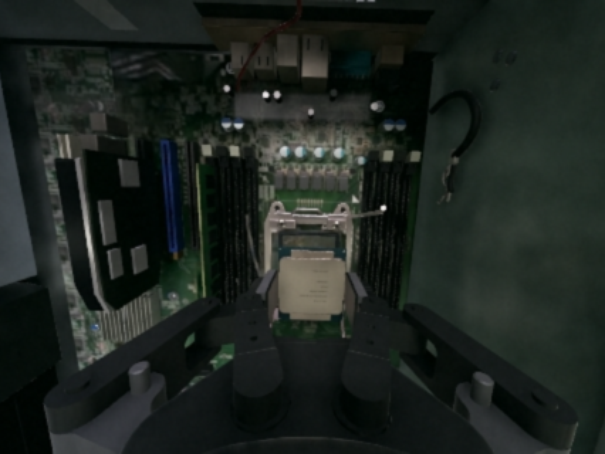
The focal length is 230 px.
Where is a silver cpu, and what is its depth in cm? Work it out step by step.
Pixel: (323, 275)
Endpoints: (310, 320), (312, 247)
Size in the image = √((312 - 310)² + (320 - 247)²) = 73 px
Real size ≈ 5.1 cm
Depth = focal length · real size / size in the image = 230 · 5.1 / 73 = 16.1 cm
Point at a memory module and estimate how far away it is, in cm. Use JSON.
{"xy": [206, 197], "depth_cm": 17.1}
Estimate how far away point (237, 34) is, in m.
0.15
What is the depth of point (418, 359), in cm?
10.1
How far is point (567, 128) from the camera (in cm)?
8.5
